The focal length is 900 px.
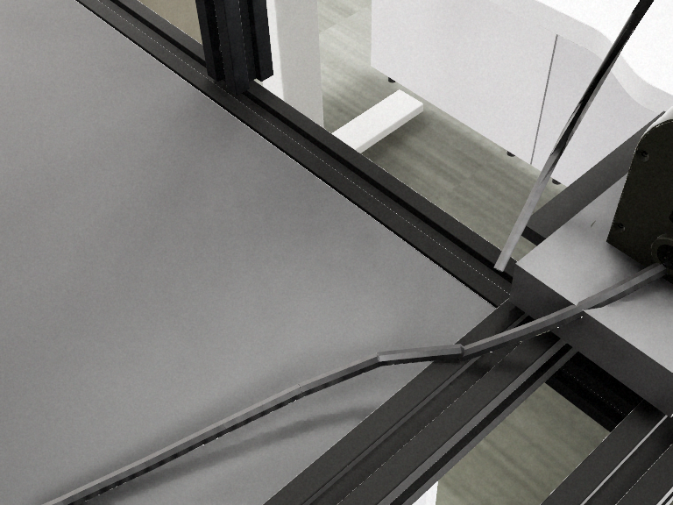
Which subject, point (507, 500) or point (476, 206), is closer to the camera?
point (507, 500)

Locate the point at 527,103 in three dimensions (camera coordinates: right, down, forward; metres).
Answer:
(0.313, -0.244, 1.479)

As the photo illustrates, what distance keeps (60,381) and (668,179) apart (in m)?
0.273

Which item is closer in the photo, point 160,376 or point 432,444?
point 432,444

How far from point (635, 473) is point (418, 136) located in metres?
1.314

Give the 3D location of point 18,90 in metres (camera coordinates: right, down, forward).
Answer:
(-0.195, -0.099, 0.553)

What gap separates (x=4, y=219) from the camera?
18.86 inches

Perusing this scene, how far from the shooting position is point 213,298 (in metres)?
0.439

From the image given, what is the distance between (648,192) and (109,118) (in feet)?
1.047

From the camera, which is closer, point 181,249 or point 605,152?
point 181,249

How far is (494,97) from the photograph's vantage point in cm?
153.1

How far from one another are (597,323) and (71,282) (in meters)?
0.253

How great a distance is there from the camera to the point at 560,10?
1.900 feet

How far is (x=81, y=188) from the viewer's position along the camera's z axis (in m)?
0.493

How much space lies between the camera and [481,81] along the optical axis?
60.41 inches

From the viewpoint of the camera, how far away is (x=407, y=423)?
1.205 ft

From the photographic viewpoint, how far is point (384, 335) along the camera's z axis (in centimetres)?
42.1
